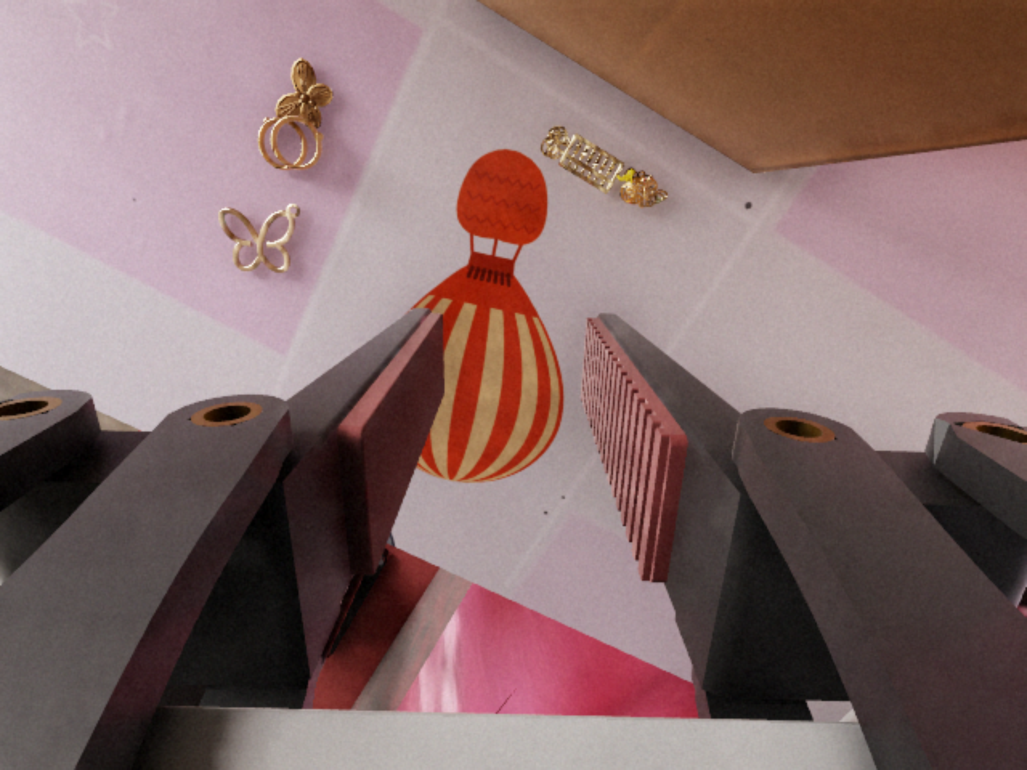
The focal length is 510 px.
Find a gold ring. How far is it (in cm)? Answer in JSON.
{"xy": [275, 145], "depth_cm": 12.9}
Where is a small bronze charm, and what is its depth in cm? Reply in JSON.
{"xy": [307, 92], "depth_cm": 12.8}
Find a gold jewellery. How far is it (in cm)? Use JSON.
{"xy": [633, 172], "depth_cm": 13.1}
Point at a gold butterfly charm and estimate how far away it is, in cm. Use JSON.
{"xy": [260, 243], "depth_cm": 14.0}
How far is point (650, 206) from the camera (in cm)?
13.4
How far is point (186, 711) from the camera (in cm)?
2.5
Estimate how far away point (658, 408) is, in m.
0.068
